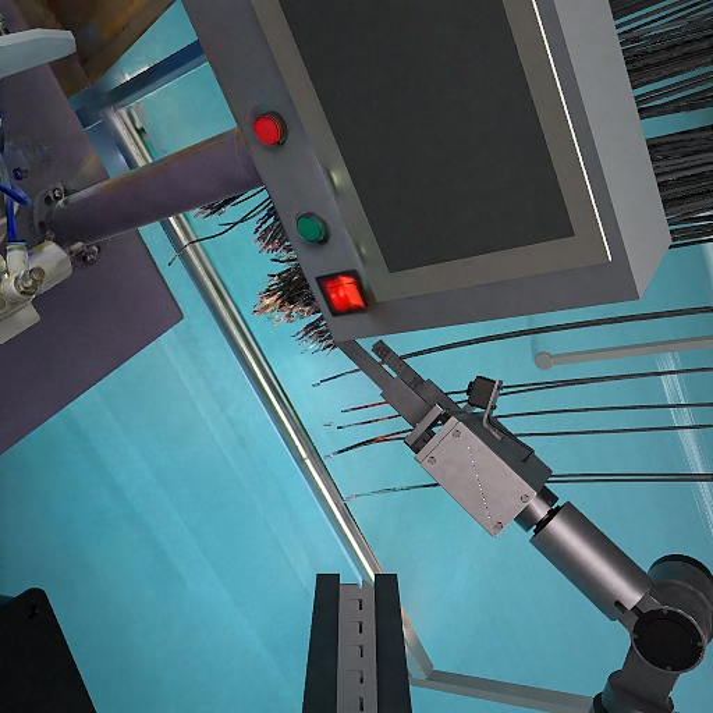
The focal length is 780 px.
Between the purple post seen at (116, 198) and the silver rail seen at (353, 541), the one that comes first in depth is the purple post.
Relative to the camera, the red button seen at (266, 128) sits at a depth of 0.41 meters.
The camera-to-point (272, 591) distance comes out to 1.45 meters.
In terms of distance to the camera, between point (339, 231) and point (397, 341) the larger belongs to point (397, 341).
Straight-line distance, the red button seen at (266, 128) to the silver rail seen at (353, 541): 1.00 meters.
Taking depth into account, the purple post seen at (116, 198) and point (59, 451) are 0.71 meters apart.
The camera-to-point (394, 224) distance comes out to 0.41 meters.
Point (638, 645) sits 0.56 meters from the camera.
